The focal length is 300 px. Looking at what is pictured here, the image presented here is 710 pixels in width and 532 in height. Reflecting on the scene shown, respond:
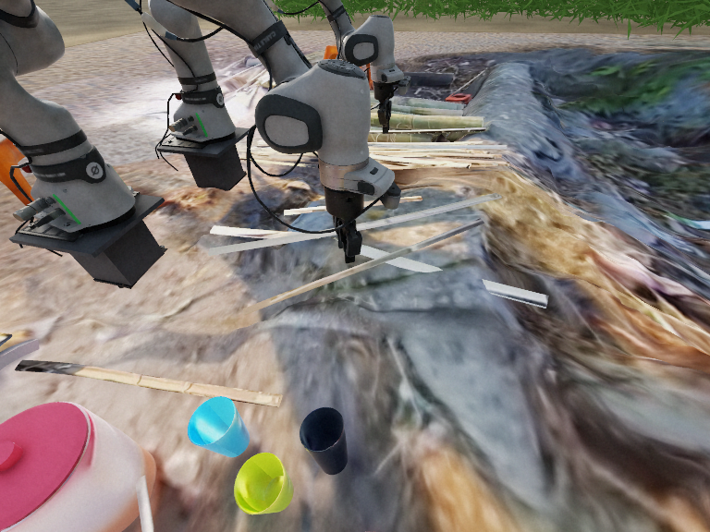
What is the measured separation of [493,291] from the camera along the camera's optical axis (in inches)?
25.26

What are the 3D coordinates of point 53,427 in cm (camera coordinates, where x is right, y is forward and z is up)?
(-37.1, 36.7, -19.8)

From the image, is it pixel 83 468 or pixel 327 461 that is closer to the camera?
pixel 83 468

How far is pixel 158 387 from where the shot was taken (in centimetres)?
60.5

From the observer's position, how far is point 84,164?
62.7cm

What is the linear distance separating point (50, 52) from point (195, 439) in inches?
29.39

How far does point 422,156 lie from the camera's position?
1198mm

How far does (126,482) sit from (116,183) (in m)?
0.627

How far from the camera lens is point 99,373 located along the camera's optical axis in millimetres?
620

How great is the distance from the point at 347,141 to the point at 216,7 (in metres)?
0.251

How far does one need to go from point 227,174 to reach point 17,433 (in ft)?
3.152

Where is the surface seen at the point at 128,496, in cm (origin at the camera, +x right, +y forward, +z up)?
(-32.8, 43.3, -33.5)

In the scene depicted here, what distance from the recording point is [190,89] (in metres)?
0.931

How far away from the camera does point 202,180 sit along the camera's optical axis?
1.150m

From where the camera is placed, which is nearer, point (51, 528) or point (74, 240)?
point (51, 528)

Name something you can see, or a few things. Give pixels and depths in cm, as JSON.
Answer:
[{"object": "split bamboo strip", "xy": [201, 391], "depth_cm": 60.1}, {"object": "pale strip", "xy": [508, 291], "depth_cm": 63.4}, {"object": "black cup", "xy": [321, 439], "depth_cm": 51.9}, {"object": "single bamboo strip", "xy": [368, 223], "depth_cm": 85.4}, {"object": "blue cup", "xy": [230, 429], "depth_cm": 46.3}, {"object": "lime green cup", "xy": [275, 493], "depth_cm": 48.3}]

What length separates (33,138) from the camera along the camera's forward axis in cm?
56.0

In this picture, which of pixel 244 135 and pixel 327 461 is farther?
pixel 244 135
